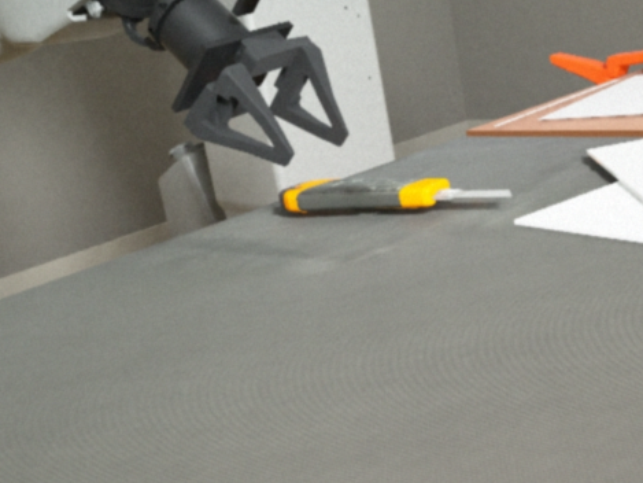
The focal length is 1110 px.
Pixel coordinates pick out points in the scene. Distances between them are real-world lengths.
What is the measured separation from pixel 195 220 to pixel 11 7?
0.643m

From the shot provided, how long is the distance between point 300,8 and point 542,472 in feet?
3.177

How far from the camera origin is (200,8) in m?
0.853

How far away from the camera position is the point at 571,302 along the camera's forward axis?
1.822 ft

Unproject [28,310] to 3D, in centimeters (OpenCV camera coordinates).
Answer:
(-19.6, 4.6, 73.4)

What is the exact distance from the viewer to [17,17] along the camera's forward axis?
37.47 inches

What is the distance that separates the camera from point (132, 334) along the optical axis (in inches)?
25.19

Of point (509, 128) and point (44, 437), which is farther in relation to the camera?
point (509, 128)

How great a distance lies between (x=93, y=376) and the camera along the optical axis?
0.579 meters

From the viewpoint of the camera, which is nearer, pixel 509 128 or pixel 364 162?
pixel 509 128

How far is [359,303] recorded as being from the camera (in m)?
0.616

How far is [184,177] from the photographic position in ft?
5.105

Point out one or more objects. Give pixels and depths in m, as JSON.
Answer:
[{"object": "orange spring clamp", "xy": [560, 59], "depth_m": 1.261}]

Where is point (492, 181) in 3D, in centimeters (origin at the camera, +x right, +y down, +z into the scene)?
(13.0, -4.5, 84.8)

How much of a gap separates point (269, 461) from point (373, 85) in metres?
0.970

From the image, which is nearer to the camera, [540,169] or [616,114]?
[540,169]

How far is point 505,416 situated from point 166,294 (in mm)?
321

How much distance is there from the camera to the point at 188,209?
1.574 metres
